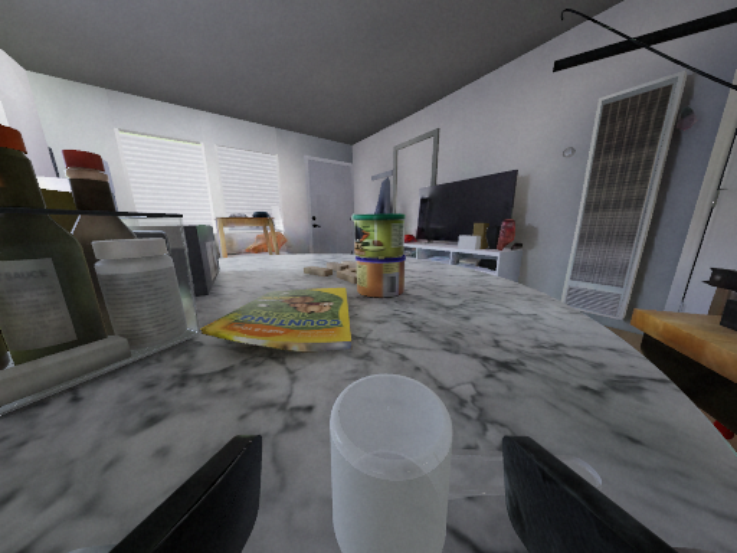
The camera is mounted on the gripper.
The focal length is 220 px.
For this image, determine the depth of the white scooper at pixel (x=392, y=428). Use millimeters. Just the number.
Answer: 76
For this image, determine the depth of the book at pixel (x=303, y=323). Use millimeters. Just the number.
Answer: 246
For this image, determine the depth of pixel (x=648, y=386). Use millimeters. Just the number.
Answer: 163
For this image, determine the depth of the open green can at pixel (x=370, y=234). Use millimeters. Just the number.
Answer: 339
For this image, determine the depth of pixel (x=255, y=428). Use millimeters. Just the number.
Answer: 131
